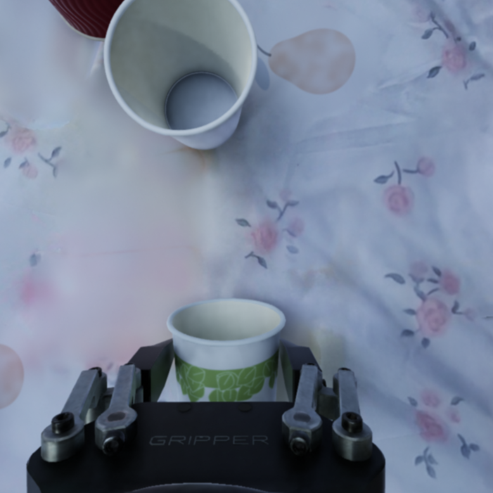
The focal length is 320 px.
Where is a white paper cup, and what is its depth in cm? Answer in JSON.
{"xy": [185, 27], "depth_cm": 17.0}
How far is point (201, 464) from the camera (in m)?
0.081
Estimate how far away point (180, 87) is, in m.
0.215
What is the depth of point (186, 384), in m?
0.166
